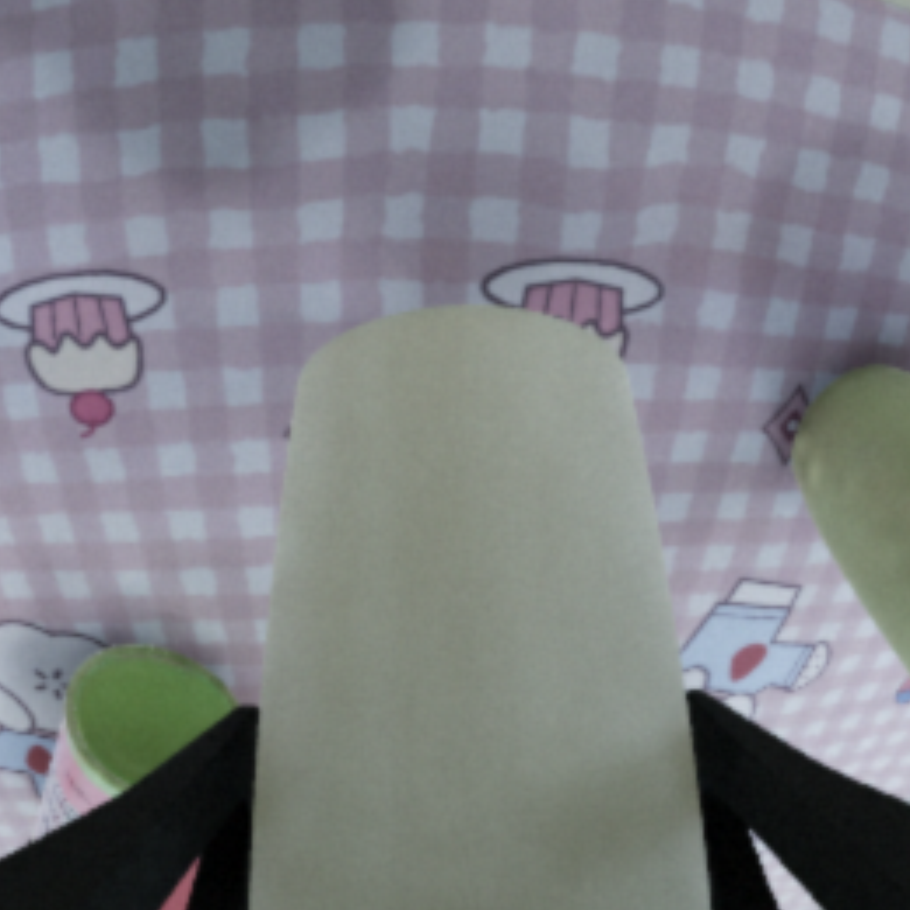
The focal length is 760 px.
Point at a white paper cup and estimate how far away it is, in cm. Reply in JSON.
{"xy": [460, 834], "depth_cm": 7.1}
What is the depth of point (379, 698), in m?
0.078
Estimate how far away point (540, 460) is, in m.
0.089
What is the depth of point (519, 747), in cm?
7.5
